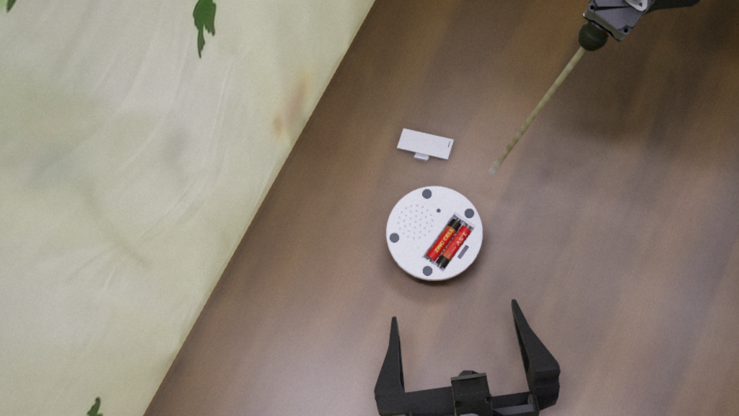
The z-distance from the camera to pixel (351, 388) is 73.3 cm.
The estimated depth of pixel (243, 391) from the camera is 74.3 cm.
The distance from the camera to pixel (245, 276) is 78.0 cm.
The distance between the lens and the white battery cover seen at (406, 142) is 80.3 cm.
The photo places the red battery seen at (453, 243) at a depth of 72.6 cm.
